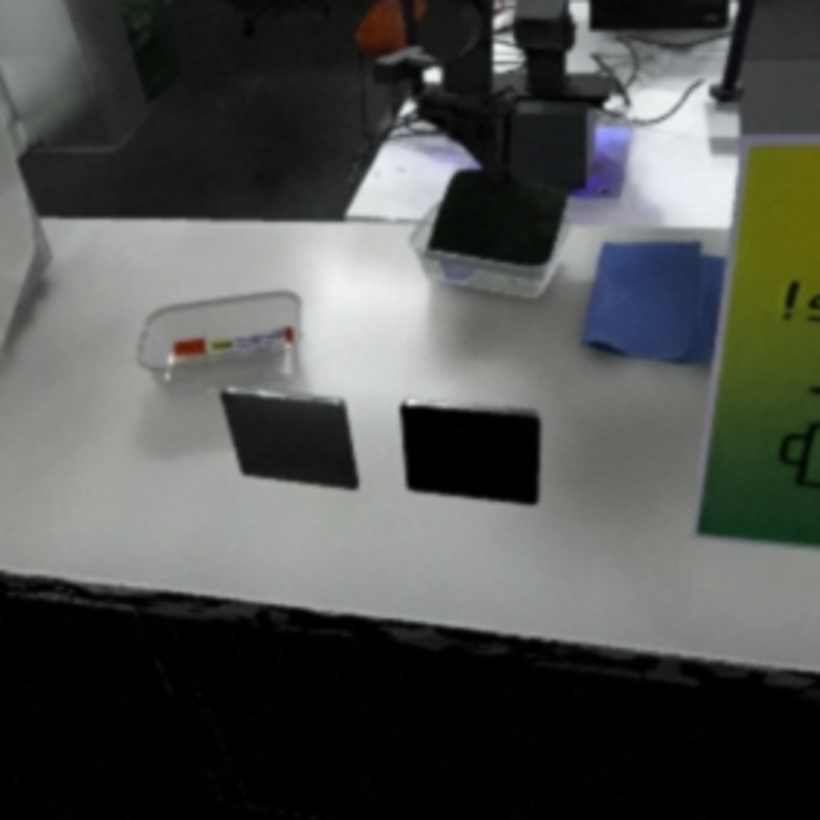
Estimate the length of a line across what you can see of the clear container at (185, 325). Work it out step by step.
Actual span ≈ 18.4 cm
Edge pixels: (137, 355), (303, 333)
Apparent span = √((303 − 137)² + (355 − 333)²) = 167 px
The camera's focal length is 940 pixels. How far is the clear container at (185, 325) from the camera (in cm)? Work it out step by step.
Depth = focal length × actual span ÷ apparent span = 940 × 18.4 ÷ 167 = 103.6 cm
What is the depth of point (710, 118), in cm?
162.4
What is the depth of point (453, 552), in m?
0.798
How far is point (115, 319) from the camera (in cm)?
113.0
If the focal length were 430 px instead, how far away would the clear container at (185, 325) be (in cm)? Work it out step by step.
Depth = focal length × actual span ÷ apparent span = 430 × 18.4 ÷ 167 = 47.4 cm
